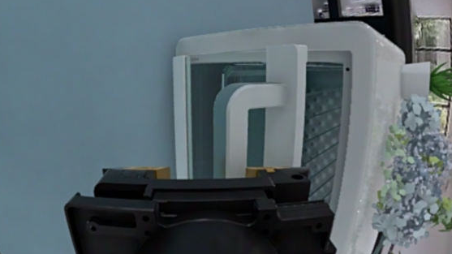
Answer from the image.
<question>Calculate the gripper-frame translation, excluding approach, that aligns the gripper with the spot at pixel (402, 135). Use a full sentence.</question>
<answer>The lateral and vertical move bringing the gripper in line with the spot at pixel (402, 135) is 20.0 centimeters to the right and 1.6 centimeters up.</answer>
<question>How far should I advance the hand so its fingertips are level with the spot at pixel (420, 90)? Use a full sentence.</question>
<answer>Along the tool axis, the spot at pixel (420, 90) sits beyond the tool tip by 10.0 centimeters.</answer>
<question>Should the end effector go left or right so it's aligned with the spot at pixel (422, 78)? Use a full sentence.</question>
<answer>To line up with the spot at pixel (422, 78), the gripper must shift right.</answer>
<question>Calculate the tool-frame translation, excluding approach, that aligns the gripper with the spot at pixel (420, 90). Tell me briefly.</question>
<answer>Move 28.9 centimeters to the right and 5.8 centimeters up.</answer>
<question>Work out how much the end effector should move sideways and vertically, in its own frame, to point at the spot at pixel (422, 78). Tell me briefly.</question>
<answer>It's 28.6 centimeters to the right and 7.4 centimeters up.</answer>
